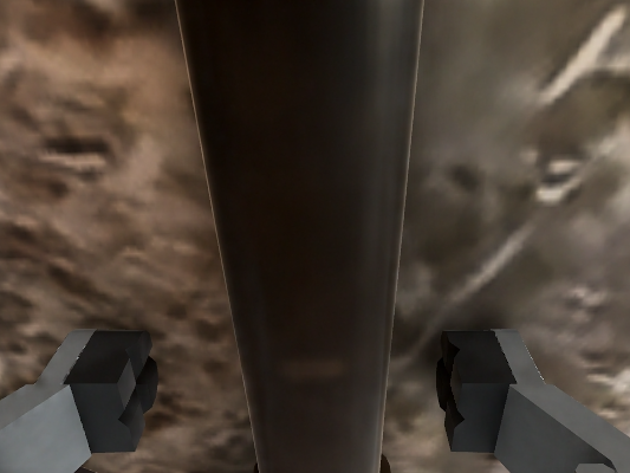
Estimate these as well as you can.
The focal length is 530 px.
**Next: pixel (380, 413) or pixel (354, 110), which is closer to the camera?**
Pixel (354, 110).

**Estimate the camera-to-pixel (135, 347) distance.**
~10.2 cm.

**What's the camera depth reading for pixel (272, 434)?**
~9.1 cm.

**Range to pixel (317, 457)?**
~9.3 cm.

